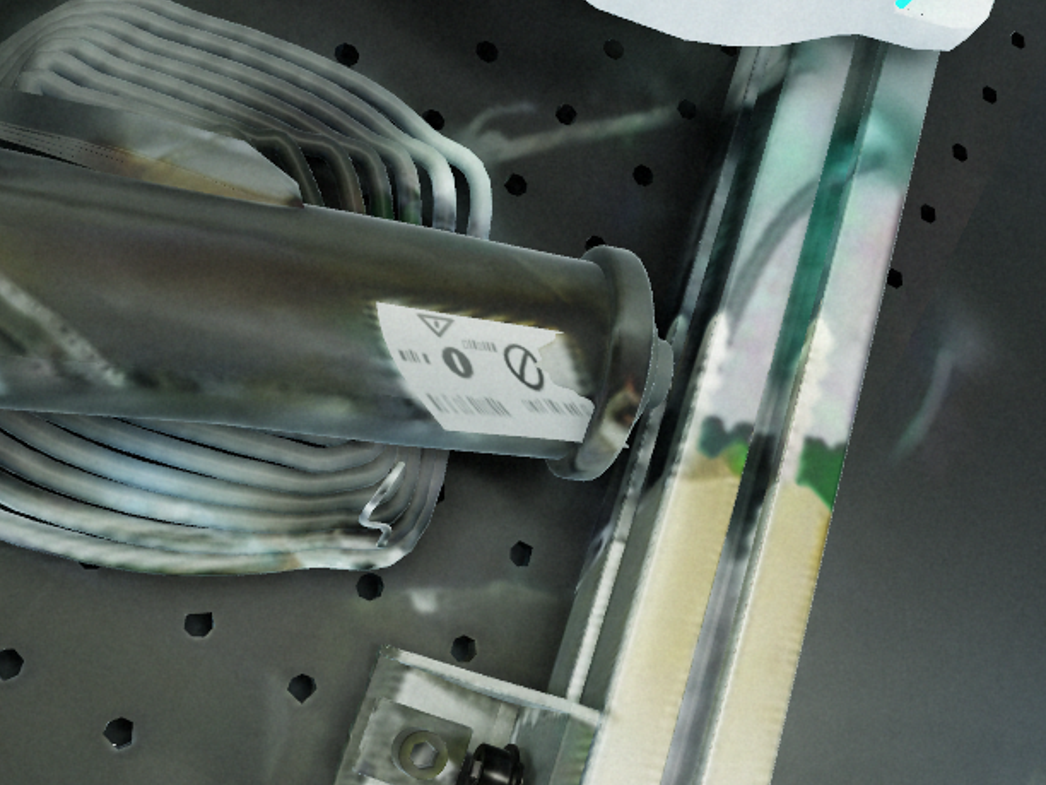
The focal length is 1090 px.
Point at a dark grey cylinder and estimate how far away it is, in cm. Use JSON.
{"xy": [175, 259], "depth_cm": 18.8}
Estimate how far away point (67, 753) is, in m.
0.212
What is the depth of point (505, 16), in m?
0.281
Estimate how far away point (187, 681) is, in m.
0.223
